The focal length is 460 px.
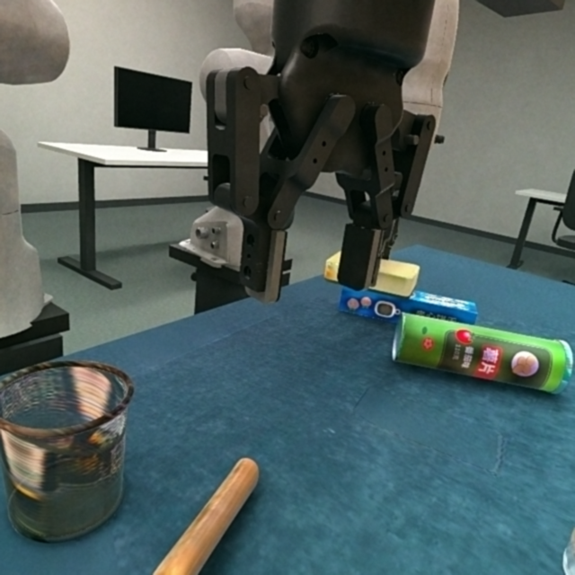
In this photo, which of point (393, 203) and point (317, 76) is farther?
point (393, 203)

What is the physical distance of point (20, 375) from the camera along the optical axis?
1.097 feet

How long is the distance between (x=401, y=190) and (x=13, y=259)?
0.474 metres

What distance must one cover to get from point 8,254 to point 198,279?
1.476ft

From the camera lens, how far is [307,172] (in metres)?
0.209

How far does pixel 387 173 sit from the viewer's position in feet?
0.797

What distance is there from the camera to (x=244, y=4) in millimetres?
776

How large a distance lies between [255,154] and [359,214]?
9.3cm

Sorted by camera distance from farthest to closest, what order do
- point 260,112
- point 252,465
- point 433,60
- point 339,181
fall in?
point 433,60 > point 252,465 > point 339,181 > point 260,112

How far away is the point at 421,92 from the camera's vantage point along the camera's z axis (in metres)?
0.493

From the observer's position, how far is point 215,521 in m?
0.309

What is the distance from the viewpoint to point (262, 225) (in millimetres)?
214

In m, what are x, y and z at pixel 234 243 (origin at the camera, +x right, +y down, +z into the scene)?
(-0.103, -0.084, 0.882)

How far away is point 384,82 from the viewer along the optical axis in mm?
229

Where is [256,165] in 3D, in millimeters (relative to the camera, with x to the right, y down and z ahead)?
(-13, -52, 196)

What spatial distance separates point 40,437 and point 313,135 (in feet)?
0.787

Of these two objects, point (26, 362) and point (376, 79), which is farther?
point (26, 362)
